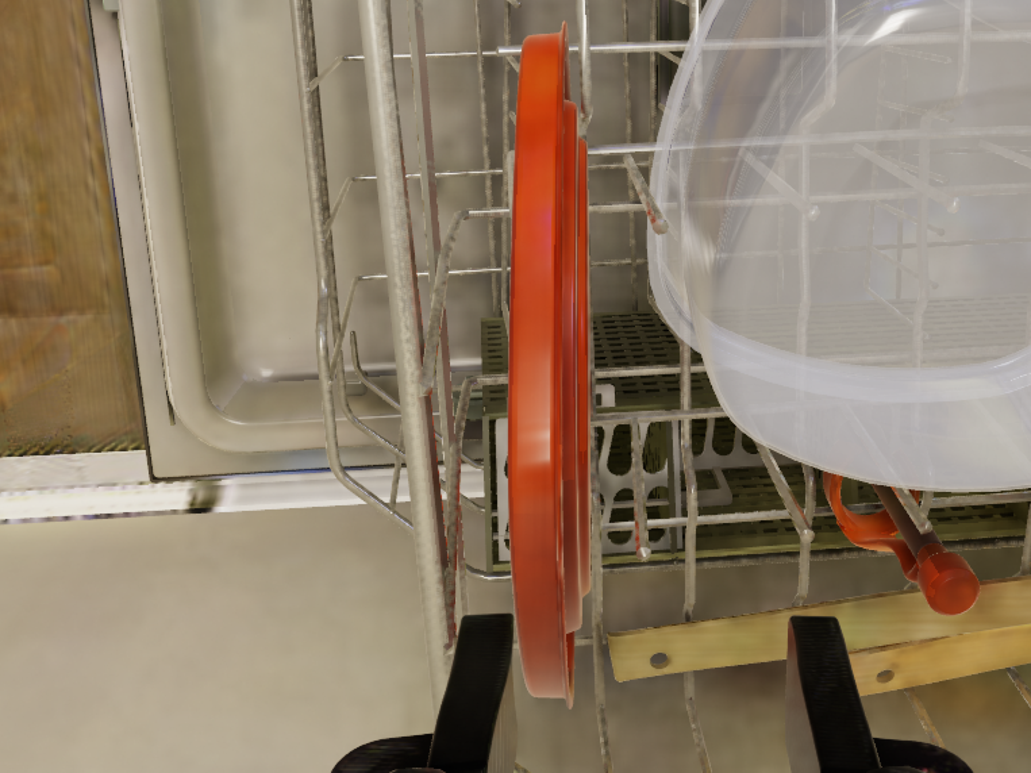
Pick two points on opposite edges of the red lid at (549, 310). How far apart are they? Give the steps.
Real span ~ 15.6 cm
Opposite edges: (549, 34), (549, 696)
Apparent span = 696 - 34 = 662 px
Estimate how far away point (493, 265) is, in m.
0.699
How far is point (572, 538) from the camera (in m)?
0.269
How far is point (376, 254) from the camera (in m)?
0.753
